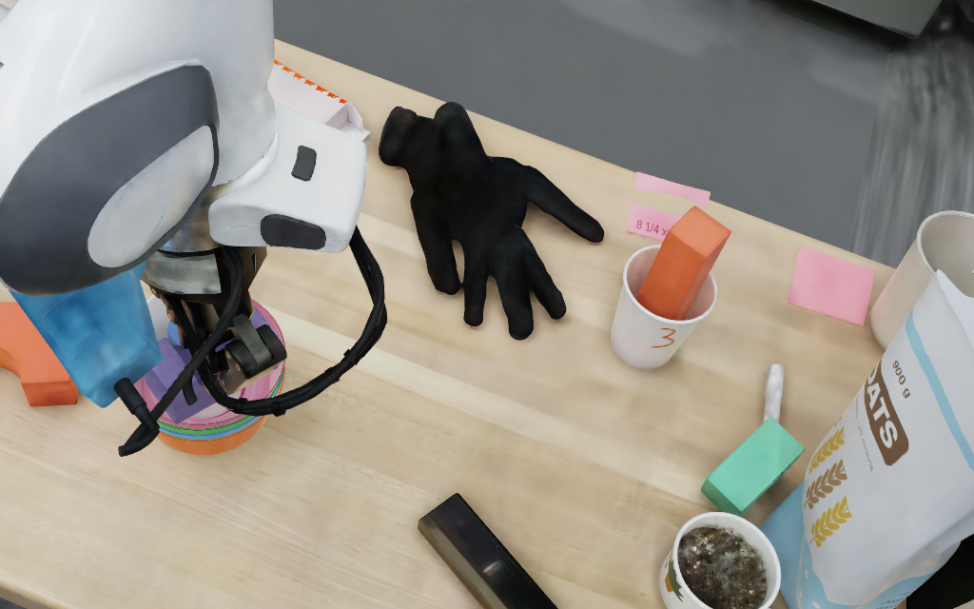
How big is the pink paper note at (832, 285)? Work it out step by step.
True span ≈ 7.5 cm
Edge pixels: (793, 274), (869, 297)
Span in the image = √((869 - 793)² + (297 - 274)²) = 79 px
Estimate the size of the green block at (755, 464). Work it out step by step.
True span ≈ 8.3 cm
Edge pixels: (715, 505), (788, 432)
Span in the image = √((788 - 715)² + (505 - 432)²) = 103 px
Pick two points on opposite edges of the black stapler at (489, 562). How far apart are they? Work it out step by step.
True span ≈ 4.1 cm
Edge pixels: (464, 585), (505, 549)
Span in the image = √((505 - 464)² + (585 - 549)²) = 55 px
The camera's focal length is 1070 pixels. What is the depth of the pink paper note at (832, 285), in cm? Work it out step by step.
Depth = focal length · true span / span in the image = 1070 · 7.5 / 79 = 101.6 cm
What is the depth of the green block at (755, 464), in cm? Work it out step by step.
Depth = focal length · true span / span in the image = 1070 · 8.3 / 103 = 86.2 cm
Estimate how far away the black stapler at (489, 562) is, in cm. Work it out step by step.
Depth = focal length · true span / span in the image = 1070 · 4.1 / 55 = 79.8 cm
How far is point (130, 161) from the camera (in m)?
0.386
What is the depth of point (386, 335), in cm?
91.1
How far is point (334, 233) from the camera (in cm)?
51.6
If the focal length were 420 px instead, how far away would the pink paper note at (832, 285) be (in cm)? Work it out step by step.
Depth = focal length · true span / span in the image = 420 · 7.5 / 79 = 39.9 cm
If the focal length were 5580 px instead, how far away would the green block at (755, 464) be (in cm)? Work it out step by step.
Depth = focal length · true span / span in the image = 5580 · 8.3 / 103 = 449.7 cm
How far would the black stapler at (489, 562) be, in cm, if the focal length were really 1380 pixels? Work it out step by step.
Depth = focal length · true span / span in the image = 1380 · 4.1 / 55 = 102.9 cm
